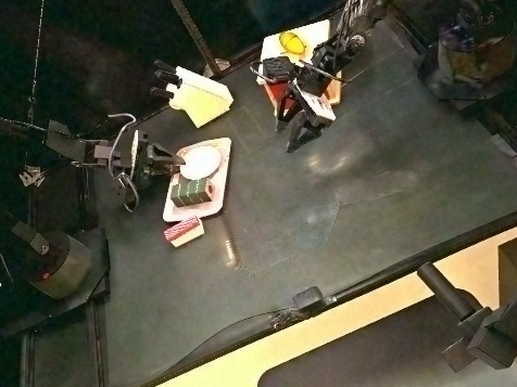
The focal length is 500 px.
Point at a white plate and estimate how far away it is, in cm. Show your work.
Location: (200, 157)
Endpoints: (185, 177), (214, 148)
Span in the image = sqrt((214 - 185)**2 + (177 - 148)**2) = 41 px
Actual span ~ 9.9 cm
Distance = focal length * actual span / span in the image = 500 * 9.9 / 41 = 120.7 cm
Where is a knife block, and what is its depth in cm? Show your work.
Location: (201, 95)
Endpoints: (169, 86), (223, 112)
Span in the image = sqrt((223 - 169)**2 + (112 - 86)**2) = 60 px
Actual span ~ 14.3 cm
Distance = focal length * actual span / span in the image = 500 * 14.3 / 60 = 119.2 cm
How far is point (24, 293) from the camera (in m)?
1.065
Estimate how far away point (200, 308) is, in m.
0.945
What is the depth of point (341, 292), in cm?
84.5
